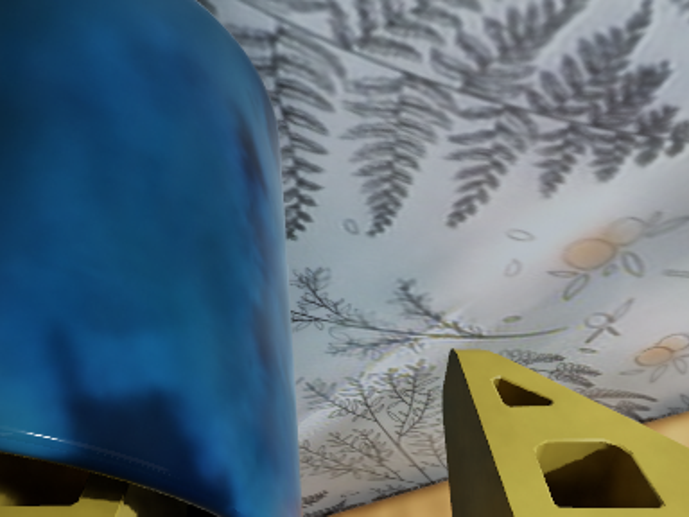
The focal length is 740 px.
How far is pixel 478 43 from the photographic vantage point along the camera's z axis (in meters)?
0.130

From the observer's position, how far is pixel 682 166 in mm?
157

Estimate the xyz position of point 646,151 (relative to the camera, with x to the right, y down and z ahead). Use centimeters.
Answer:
(6.2, -2.2, 15.3)

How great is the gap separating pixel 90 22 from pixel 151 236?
0.114ft

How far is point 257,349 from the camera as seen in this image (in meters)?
0.087

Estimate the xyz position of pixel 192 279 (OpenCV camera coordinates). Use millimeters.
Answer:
(-17, 2, 81)

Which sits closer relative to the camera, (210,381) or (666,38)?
(210,381)

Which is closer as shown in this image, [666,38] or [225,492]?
[225,492]

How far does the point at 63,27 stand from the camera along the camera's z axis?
0.093 m

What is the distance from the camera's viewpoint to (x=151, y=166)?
0.283 feet

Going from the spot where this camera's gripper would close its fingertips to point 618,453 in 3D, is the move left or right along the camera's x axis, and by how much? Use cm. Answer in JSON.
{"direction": "right", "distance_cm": 3.3}

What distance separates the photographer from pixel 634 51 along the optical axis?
5.26 inches

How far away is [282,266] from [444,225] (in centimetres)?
6.7

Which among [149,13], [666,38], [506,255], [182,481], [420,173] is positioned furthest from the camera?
[506,255]

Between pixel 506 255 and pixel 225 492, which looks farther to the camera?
pixel 506 255

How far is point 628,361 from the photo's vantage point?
0.218 m

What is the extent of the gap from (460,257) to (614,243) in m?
0.036

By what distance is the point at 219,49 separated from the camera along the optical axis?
0.375 feet

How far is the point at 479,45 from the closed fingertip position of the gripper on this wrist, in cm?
6.5

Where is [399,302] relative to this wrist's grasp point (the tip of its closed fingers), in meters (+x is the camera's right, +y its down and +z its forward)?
(0.018, -0.005, 0.085)

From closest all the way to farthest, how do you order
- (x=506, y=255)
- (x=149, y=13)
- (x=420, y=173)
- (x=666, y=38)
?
(x=149, y=13)
(x=666, y=38)
(x=420, y=173)
(x=506, y=255)

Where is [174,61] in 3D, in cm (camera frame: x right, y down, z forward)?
(-2.3, -2.7, 10.2)

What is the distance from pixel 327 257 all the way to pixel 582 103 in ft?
0.216

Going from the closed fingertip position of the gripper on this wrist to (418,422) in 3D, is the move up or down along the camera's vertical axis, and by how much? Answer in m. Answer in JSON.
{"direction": "down", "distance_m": 0.038}

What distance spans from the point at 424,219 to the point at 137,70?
8.5cm

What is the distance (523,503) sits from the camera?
0.073 m

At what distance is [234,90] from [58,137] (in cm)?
3.7
